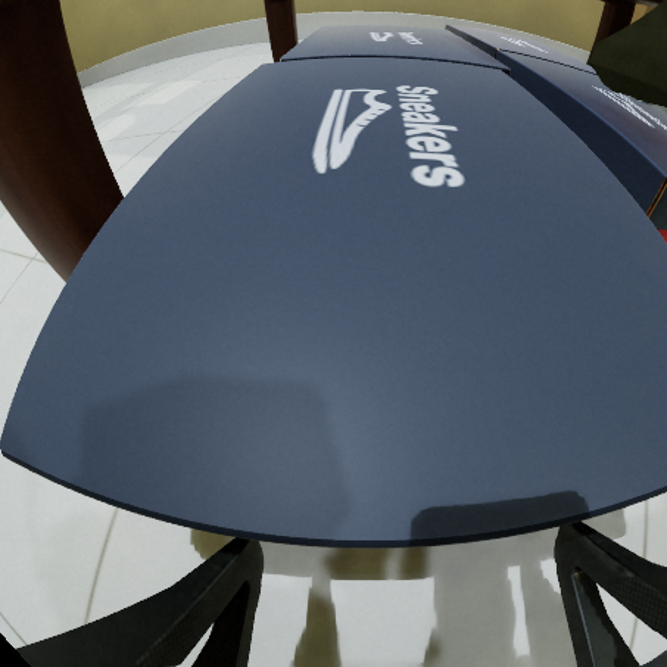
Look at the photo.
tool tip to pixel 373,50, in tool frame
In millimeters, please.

left 17 millimetres, then up 265 millimetres, then forward 247 millimetres

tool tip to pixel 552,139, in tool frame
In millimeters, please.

right 79 millimetres, then up 140 millimetres, then forward 100 millimetres

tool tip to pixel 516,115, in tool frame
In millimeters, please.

right 67 millimetres, then up 157 millimetres, then forward 121 millimetres

